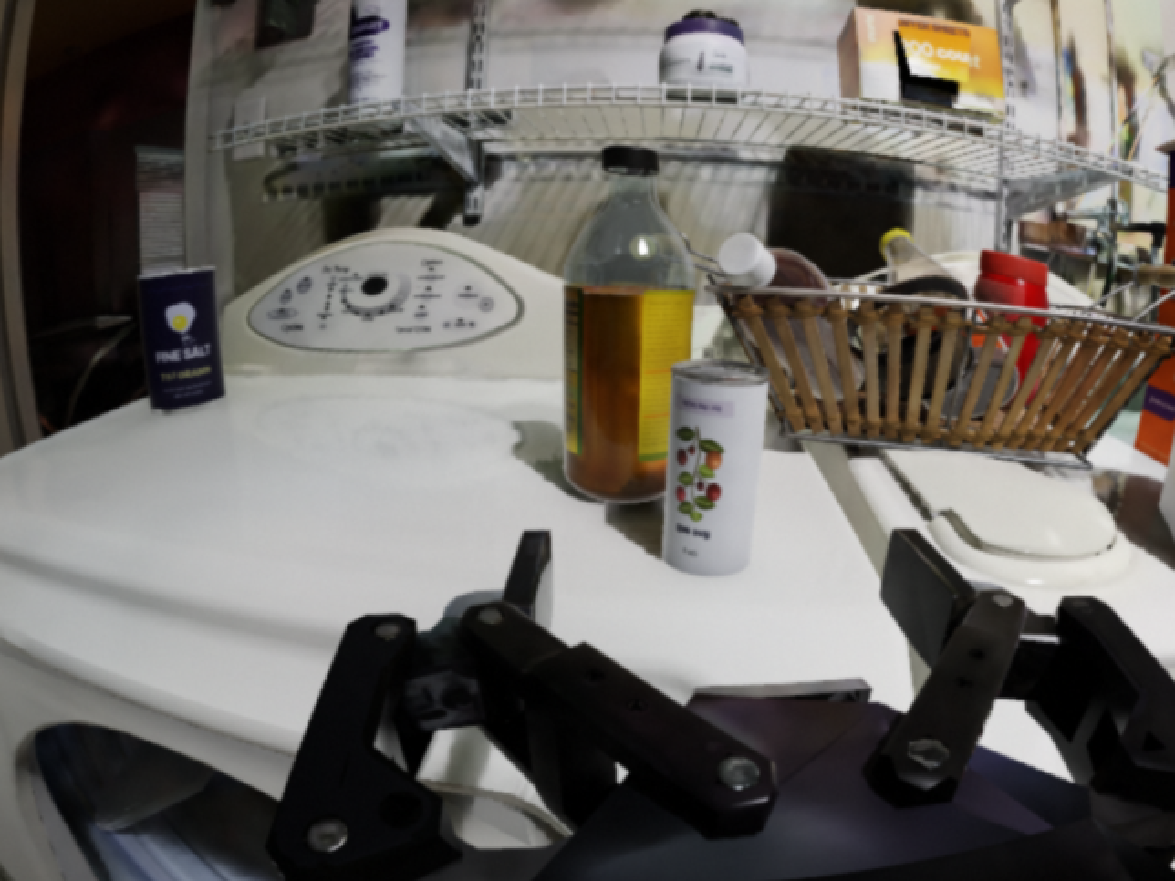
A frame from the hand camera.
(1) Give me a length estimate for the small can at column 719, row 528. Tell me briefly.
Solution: around 0.095 meters
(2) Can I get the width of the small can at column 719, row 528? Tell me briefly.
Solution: Just about 0.039 meters.
